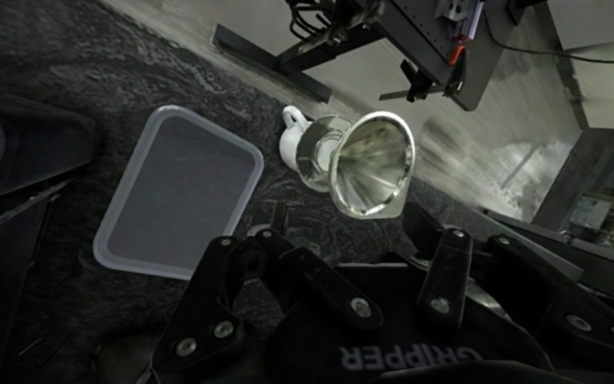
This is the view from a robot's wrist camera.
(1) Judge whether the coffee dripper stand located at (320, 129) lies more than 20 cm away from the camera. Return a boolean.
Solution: True
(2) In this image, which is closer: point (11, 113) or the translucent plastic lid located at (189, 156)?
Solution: Point (11, 113).
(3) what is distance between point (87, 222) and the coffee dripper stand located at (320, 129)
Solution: 30.2 cm.
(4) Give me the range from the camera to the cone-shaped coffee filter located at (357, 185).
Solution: 27.2 cm.
